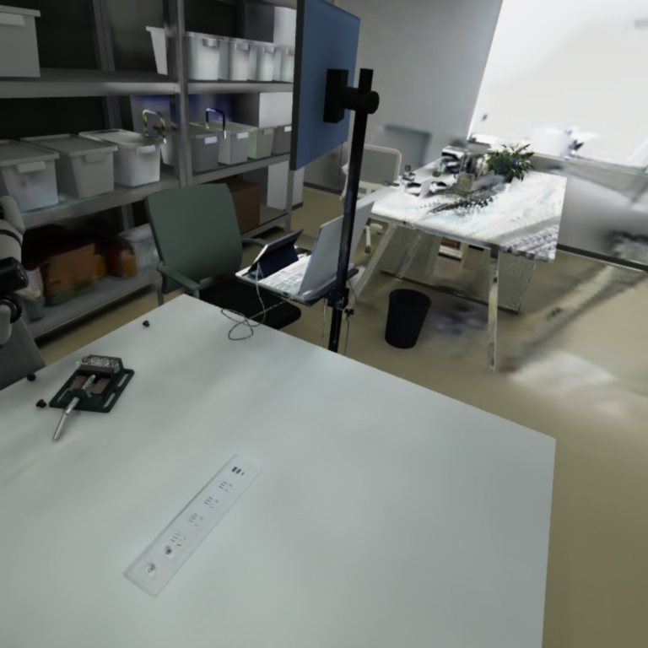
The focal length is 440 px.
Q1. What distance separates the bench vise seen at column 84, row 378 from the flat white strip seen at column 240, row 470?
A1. It comes to 45.3 cm.

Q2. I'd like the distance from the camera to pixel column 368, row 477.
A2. About 90.5 cm.

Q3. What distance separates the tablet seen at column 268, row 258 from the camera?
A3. Approximately 140.8 cm.

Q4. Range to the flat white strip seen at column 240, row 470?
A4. Approximately 88.4 cm.

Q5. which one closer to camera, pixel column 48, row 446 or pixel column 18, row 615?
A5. I'd say pixel column 18, row 615.

